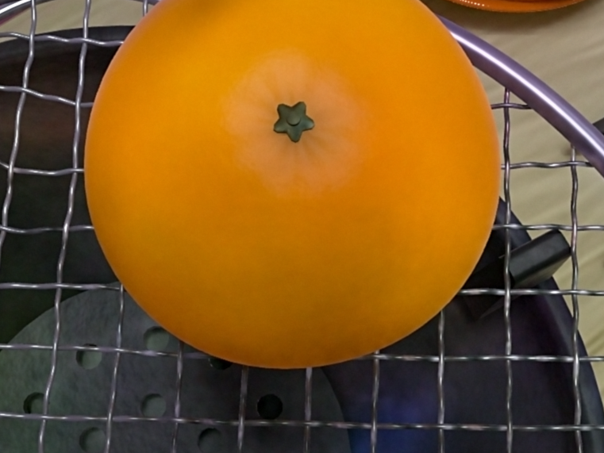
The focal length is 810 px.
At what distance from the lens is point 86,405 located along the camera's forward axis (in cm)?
25.0

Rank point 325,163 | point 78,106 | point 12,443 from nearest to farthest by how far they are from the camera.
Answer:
point 325,163, point 78,106, point 12,443

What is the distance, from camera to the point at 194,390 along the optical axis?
0.828 ft

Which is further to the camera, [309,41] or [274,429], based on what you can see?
[274,429]

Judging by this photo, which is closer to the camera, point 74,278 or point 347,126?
point 347,126

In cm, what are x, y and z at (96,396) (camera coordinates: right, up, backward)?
(-6.4, -5.3, -25.1)

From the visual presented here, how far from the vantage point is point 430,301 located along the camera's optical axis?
13.7cm

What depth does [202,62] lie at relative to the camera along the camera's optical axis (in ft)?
0.411

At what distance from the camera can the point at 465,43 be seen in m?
0.185

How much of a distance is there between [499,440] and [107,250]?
0.420 ft

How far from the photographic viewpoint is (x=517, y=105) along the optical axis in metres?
0.186

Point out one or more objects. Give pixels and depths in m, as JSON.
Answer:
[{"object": "orange", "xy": [211, 142], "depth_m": 0.122}]

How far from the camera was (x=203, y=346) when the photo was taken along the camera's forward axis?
0.140 m

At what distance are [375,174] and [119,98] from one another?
4.4cm

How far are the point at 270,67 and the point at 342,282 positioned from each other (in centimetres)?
3.5

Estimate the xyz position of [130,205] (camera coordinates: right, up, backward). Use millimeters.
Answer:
(-27, 3, -129)

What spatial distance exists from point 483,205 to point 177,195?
0.168ft

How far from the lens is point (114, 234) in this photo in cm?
13.4
